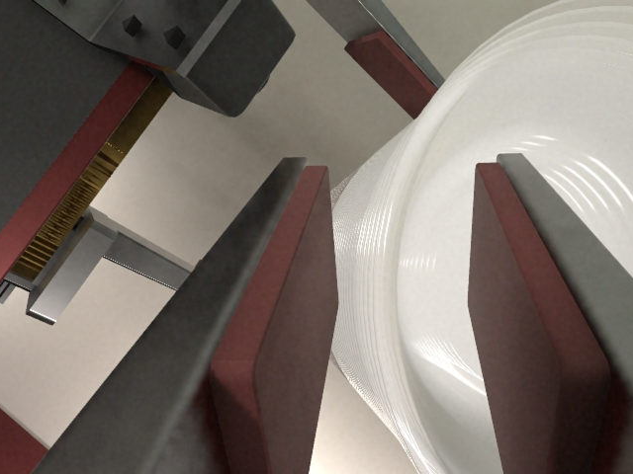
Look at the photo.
To be level with the surface at [40, 234], the gripper must still advance 4.3 cm.
In the end effector frame, the vertical misalignment between the approach axis and the surface at [226, 114] is 0.9 cm up.
To center on the surface at [40, 234], the arm must translate left.
Along the gripper's pointing direction, the surface at [68, 243] lies ahead of the fingertips by 4.6 cm.
For the TCP to aim directly at the surface at [68, 243], the required in-plane correction is 8.4 cm to the left and 2.7 cm down.
The surface at [226, 114] appears at a camera distance of 10.6 cm.
